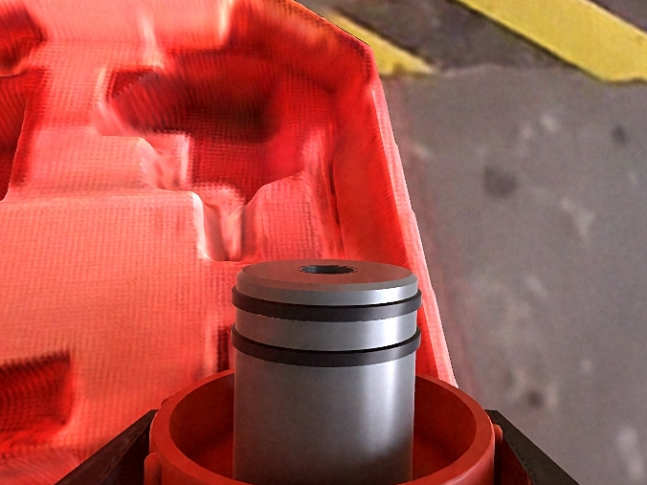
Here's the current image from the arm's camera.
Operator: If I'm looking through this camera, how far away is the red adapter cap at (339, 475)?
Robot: approx. 84 mm
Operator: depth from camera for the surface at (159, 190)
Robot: approx. 150 mm
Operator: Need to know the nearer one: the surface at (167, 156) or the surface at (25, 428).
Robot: the surface at (25, 428)
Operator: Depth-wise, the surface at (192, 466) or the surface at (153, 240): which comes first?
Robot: the surface at (192, 466)
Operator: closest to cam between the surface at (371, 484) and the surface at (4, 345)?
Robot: the surface at (371, 484)
